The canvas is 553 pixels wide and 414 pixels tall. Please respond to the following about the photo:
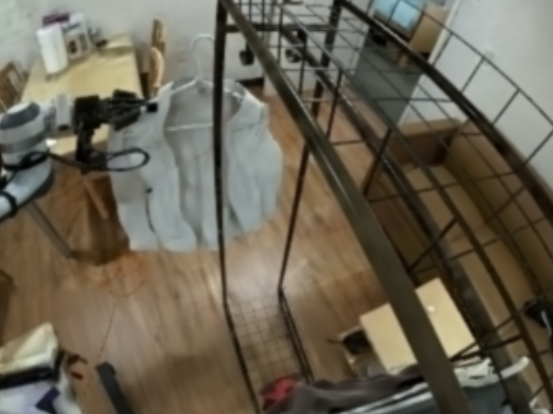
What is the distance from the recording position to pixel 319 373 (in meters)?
1.458

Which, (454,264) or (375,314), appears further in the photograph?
(375,314)

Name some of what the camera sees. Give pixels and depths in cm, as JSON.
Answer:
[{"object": "clothes rack", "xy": [398, 281], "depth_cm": 15.3}, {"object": "maroon garment", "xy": [393, 385], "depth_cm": 45.2}]

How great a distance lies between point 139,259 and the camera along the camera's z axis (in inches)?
67.83

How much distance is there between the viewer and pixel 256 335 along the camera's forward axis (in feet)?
5.099

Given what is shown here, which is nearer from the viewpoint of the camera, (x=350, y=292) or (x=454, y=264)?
(x=454, y=264)

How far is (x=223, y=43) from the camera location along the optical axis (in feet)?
1.619

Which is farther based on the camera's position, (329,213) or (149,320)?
(329,213)

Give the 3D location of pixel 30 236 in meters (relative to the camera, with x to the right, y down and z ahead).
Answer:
(-1.709, 0.163, 1.711)

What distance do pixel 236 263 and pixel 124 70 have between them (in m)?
1.331

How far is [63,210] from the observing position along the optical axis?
1.870 m

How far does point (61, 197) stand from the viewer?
1.933m

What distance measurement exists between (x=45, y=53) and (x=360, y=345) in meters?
2.483

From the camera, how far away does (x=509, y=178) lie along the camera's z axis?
1526 millimetres

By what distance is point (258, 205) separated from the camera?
107.1cm

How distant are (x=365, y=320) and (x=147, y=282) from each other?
1198 mm

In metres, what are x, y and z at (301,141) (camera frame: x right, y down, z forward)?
(0.197, -0.539, 2.519)

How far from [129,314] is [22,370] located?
90.4 centimetres
